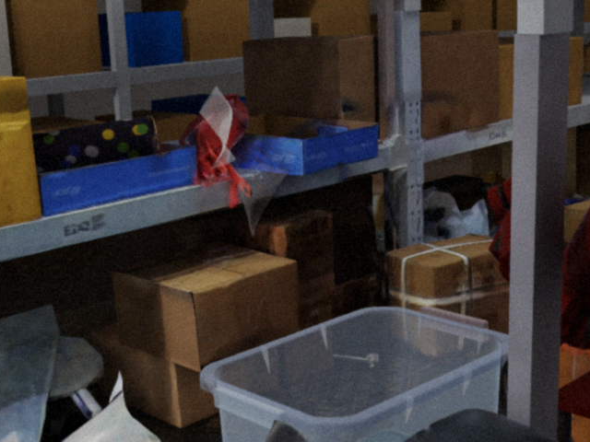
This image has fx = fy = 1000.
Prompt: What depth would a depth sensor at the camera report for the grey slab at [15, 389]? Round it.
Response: 6 ft

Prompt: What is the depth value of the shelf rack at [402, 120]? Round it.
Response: 7 ft

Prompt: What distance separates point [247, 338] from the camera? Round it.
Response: 6 ft

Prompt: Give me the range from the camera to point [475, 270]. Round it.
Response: 7 ft

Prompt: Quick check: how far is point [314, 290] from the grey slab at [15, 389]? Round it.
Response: 2 ft

